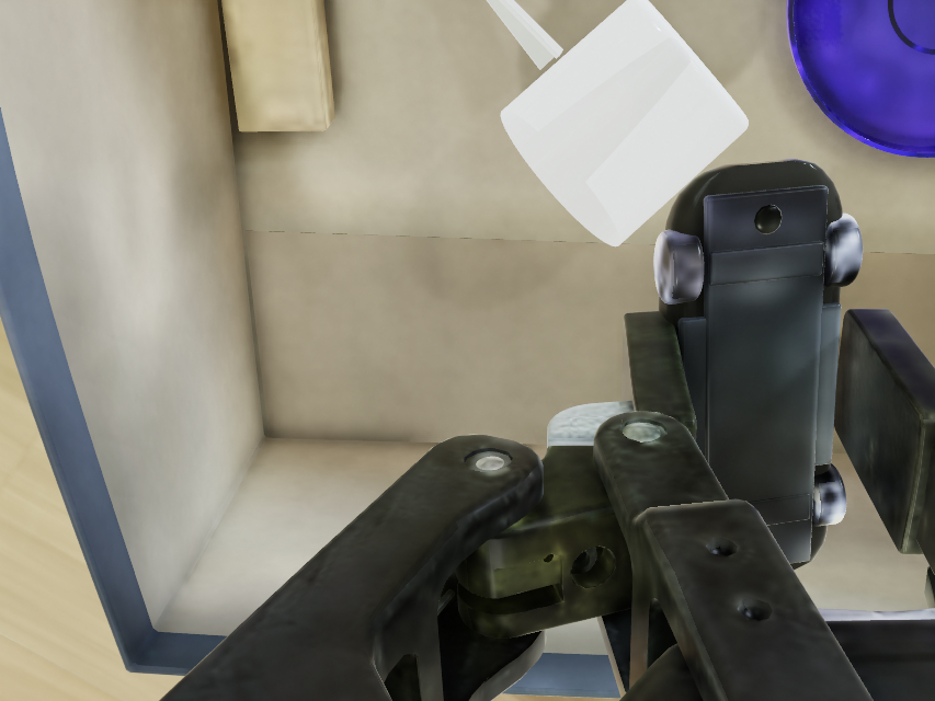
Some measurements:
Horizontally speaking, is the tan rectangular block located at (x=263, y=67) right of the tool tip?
No
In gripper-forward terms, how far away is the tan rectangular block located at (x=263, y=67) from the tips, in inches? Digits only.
5.4
